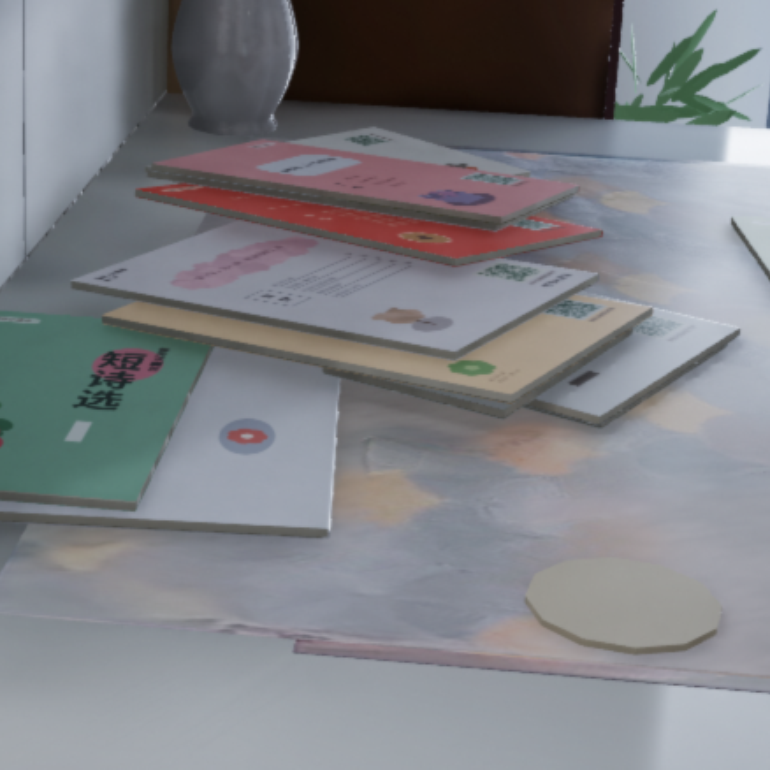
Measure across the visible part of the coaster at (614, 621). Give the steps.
Physical size ≈ 7.4 cm
Opposite edges: (527, 588), (718, 622)
Size in pixels = √((718 - 527)² + (622 - 588)²) = 194 px
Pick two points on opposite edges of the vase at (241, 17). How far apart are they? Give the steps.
Physical size ≈ 8.9 cm
Opposite edges: (179, 8), (296, 26)
Size in pixels = √((296 - 179)² + (26 - 8)²) = 118 px
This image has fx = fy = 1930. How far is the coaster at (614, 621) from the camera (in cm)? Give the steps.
Distance = focal length · physical size / size in pixels = 1930 · 7.4 / 194 = 73.6 cm
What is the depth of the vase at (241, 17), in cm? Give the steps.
Distance = focal length · physical size / size in pixels = 1930 · 8.9 / 118 = 145.6 cm
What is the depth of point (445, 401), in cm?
92.0
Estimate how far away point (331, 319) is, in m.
0.988
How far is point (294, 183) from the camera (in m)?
1.214
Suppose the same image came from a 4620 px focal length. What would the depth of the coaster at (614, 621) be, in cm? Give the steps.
Distance = focal length · physical size / size in pixels = 4620 · 7.4 / 194 = 176.2 cm
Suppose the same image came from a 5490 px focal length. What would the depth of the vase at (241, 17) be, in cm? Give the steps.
Distance = focal length · physical size / size in pixels = 5490 · 8.9 / 118 = 414.1 cm
